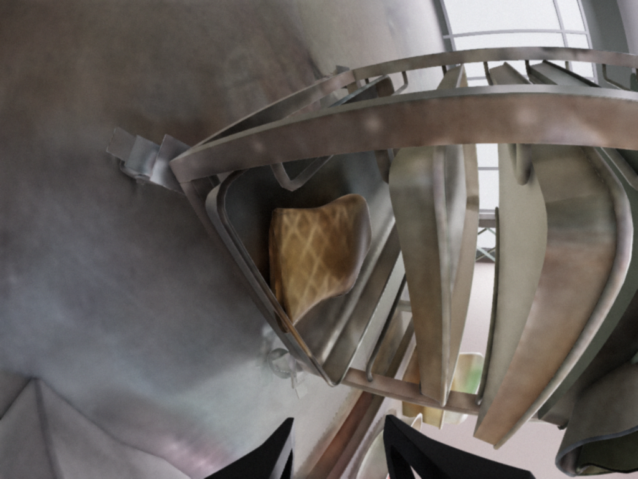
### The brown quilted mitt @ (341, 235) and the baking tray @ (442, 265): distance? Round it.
It comes to 10 in.

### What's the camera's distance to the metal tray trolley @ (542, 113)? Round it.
That's 4 in.

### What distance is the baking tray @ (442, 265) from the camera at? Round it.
Somewhere near 7 in.

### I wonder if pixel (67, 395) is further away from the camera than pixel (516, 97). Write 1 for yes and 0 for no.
1

